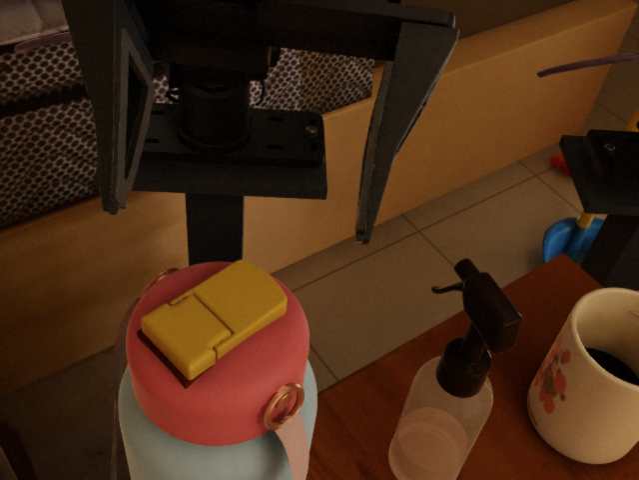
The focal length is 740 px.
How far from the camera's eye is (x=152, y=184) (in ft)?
2.193

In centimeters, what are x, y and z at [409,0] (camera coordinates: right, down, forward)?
(15.6, -41.2, 127.8)

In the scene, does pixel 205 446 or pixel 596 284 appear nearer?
pixel 205 446

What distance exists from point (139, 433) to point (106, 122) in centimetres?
12.1

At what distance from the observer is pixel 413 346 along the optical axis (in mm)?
573

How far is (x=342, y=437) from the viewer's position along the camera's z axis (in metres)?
0.515

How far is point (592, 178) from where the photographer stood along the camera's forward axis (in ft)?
2.392

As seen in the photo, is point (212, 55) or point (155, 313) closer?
point (155, 313)

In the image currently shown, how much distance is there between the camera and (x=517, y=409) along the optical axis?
0.543 metres

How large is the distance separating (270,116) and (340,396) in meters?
0.286

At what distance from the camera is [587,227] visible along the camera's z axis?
5.016ft

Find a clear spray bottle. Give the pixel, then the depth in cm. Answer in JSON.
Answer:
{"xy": [429, 417], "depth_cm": 43.1}

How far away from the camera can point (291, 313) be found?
0.286 metres

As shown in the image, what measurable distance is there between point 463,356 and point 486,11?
1161 mm

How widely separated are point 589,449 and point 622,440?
0.076ft

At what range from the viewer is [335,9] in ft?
0.856

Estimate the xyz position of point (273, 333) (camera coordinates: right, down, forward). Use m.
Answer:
(-0.017, 0.035, 0.277)

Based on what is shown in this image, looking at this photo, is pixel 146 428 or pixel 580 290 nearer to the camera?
pixel 146 428
